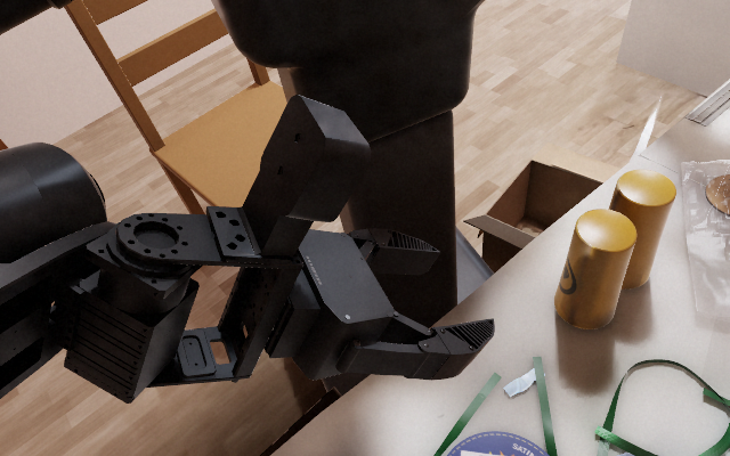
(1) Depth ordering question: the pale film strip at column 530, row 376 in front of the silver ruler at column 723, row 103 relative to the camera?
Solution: yes
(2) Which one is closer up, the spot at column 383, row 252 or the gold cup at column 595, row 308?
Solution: spot at column 383, row 252
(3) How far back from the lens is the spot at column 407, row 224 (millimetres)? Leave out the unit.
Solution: 797
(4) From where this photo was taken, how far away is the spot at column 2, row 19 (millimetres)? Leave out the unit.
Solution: 399
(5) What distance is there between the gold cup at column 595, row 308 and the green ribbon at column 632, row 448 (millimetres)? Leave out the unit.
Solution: 138
